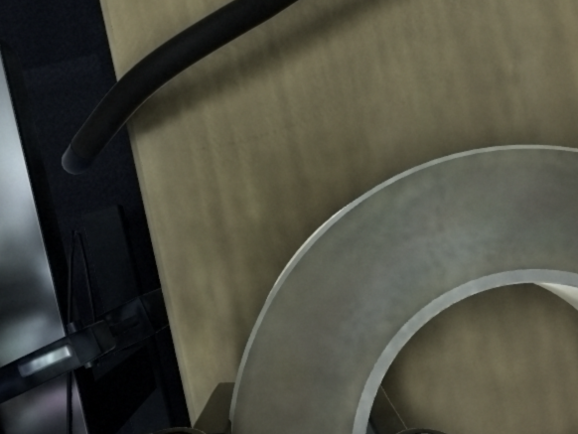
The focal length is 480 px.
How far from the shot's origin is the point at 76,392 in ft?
0.78

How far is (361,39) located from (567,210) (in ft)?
0.25

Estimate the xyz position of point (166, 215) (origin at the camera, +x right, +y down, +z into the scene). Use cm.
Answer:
(-3.6, -0.1, 14.1)

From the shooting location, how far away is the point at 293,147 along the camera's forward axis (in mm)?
141

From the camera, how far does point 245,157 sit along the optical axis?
14.1 cm

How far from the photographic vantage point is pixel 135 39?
0.14 m

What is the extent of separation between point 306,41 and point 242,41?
0.063 feet

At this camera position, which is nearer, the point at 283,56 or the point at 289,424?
the point at 289,424

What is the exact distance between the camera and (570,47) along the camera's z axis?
0.14 m

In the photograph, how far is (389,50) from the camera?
142 millimetres

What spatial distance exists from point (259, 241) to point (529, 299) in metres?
0.08

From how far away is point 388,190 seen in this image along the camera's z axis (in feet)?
0.32

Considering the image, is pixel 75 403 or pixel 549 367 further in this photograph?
pixel 75 403

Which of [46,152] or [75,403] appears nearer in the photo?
[75,403]

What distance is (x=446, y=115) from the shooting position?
5.57 inches

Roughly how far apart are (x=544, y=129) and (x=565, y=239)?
0.186 ft

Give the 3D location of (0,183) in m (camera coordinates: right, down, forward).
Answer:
(-0.147, -0.017, 0.244)
